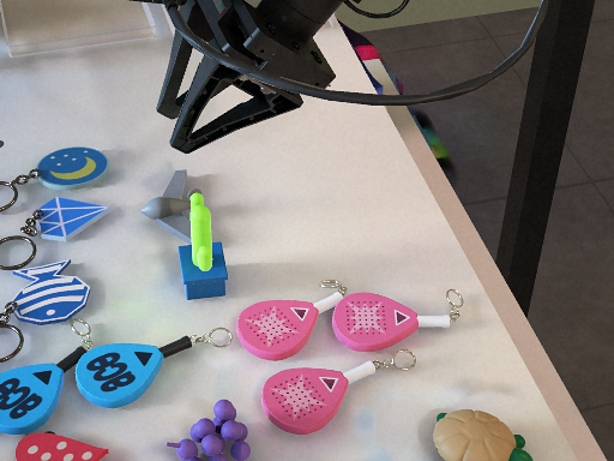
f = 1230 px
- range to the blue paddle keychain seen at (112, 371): 69.8 cm
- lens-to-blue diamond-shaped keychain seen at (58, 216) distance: 79.7 cm
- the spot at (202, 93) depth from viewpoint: 73.7 cm
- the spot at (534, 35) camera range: 63.9 cm
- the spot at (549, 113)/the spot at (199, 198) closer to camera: The spot at (199, 198)
